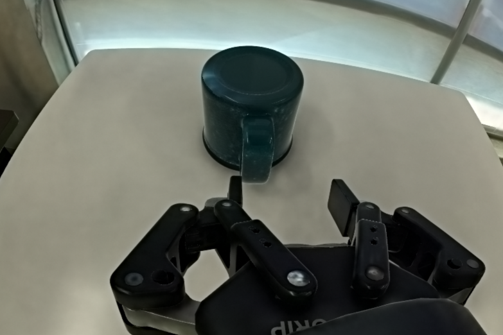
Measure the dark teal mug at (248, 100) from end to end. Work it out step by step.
Real size ~ 13.0 cm
Edge pixels: (234, 170), (259, 46)
Apparent size = sqrt((259 - 234)**2 + (170 - 46)**2) = 126 px
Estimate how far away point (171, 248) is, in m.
0.091
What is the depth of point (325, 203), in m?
0.258
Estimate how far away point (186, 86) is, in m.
0.359
